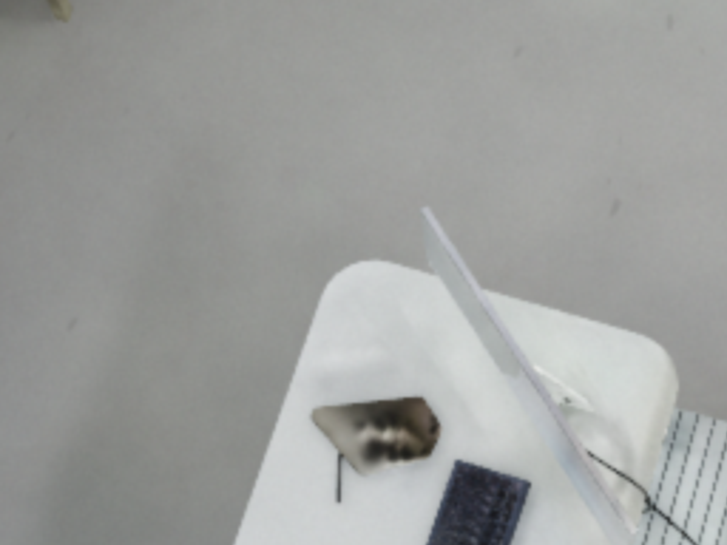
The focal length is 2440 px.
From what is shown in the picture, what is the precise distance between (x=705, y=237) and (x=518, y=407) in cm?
108.9

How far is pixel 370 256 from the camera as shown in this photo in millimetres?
5179

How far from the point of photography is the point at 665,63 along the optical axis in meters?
5.272

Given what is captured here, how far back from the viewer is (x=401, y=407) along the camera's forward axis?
4.199m

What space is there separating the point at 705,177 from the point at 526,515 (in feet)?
4.255

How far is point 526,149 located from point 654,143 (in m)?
0.275

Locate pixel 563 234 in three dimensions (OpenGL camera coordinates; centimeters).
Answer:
(42.4, 8.2, -516.1)

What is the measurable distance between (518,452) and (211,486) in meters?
1.053

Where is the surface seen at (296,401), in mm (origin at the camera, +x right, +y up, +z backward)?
(-115, -224, -4230)

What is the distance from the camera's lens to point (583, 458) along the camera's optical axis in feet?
12.225

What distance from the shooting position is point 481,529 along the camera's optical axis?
4.107 m

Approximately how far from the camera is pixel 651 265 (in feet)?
16.808

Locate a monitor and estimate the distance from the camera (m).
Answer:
[464, 290], 3.899 m

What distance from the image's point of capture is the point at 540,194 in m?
5.195

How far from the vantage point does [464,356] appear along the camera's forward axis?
4234 mm
